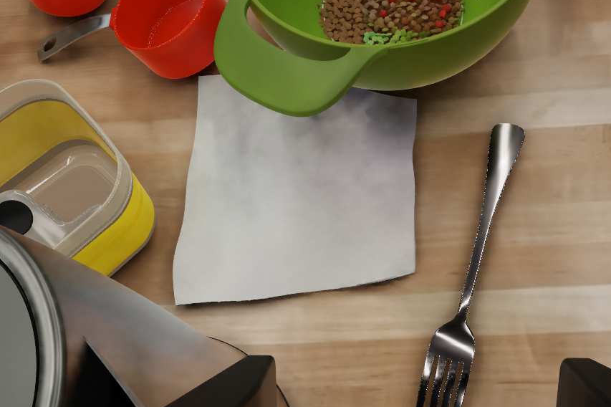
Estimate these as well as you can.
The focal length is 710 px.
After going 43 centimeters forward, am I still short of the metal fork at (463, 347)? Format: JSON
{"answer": false}
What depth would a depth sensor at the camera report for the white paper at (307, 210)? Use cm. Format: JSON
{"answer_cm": 43.6}
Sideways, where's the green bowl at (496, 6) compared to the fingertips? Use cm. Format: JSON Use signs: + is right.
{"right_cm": 5.8}
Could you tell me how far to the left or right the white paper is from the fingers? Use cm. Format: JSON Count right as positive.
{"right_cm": -4.7}
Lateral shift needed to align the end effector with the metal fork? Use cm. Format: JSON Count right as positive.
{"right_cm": 4.2}
